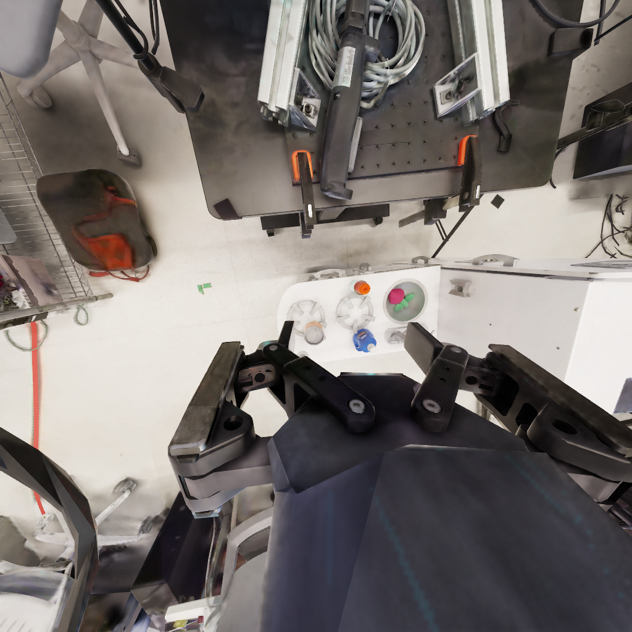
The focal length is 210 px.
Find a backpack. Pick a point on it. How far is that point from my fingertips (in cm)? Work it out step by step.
Where the fingertips would meet: pixel (348, 326), depth ≈ 17.0 cm
Backpack: pixel (102, 238), depth ≈ 87.1 cm
Forward = object depth - fingertip depth = 87.1 - 17.0 = 70.1 cm
Right of the fingertips ≈ -91.6 cm
Down from the fingertips ≈ -33.1 cm
Distance = sqrt(forward^2 + right^2 + down^2) = sqrt(70.1^2 + (-91.6)^2 + (-33.1)^2) = 120.0 cm
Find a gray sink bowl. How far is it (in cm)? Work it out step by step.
Pixel: (418, 303)
Opposite edges: (405, 278), (405, 324)
Apparent span = 324 - 278 = 46 px
Physical span ≈ 16.4 cm
Distance = focal length * physical span / apparent span = 210 * 16.4 / 46 = 74.9 cm
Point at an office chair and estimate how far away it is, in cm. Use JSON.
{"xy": [22, 48], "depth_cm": 46.6}
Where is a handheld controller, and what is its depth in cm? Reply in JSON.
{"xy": [337, 149], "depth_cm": 29.2}
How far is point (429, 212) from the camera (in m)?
0.422
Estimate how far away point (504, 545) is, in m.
0.026
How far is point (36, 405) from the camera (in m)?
1.179
